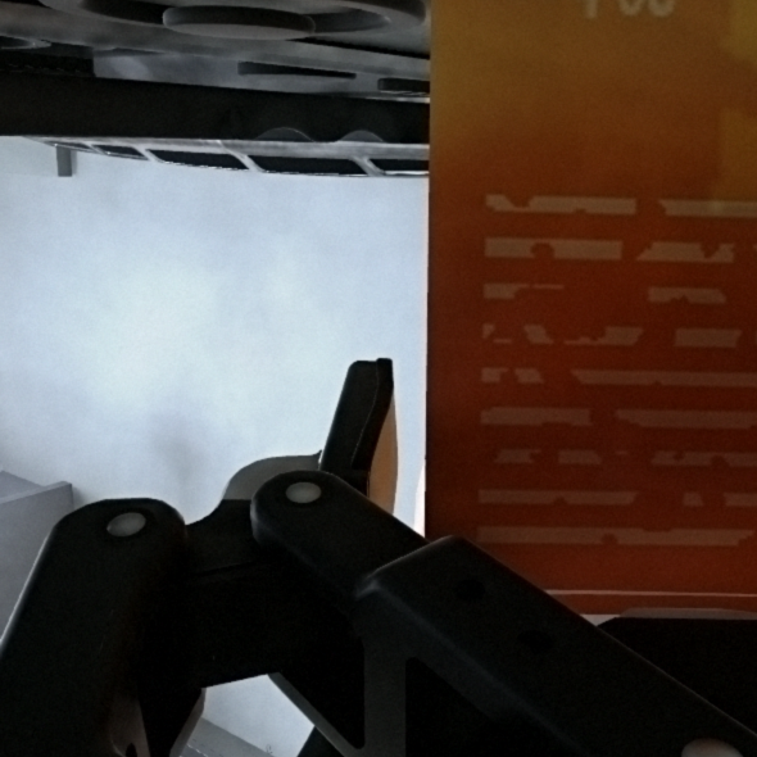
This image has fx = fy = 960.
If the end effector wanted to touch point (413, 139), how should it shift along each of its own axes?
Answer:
left by 2.4 inches; down by 1.2 inches; forward by 13.5 inches
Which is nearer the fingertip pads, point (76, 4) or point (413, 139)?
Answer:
point (76, 4)
